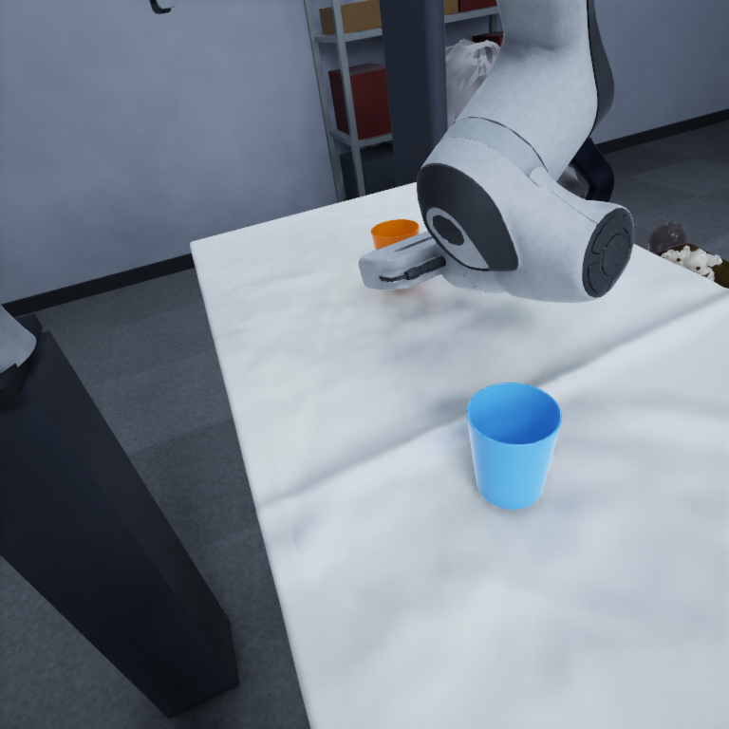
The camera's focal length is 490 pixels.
**Assess if the blue cup at [520, 415] is at a larger distance from the camera than the spot at pixel [430, 704].**
Yes.

**The spot at pixel [527, 671] is it farther from camera than the spot at pixel [253, 514]?**
No.

**Work out whether the spot at pixel [63, 724] or the spot at pixel [535, 197] is the more distant one. Reply in plain English.**
The spot at pixel [63, 724] is the more distant one.

**What's the distance to the spot at pixel [358, 303] from the camera position? In cm, please. Reply in plain English.**
66.1cm.

**how far apart the blue cup at [520, 415] and the spot at pixel [430, 704]
In cm, please. Reply in plain English.**
About 19.9cm.

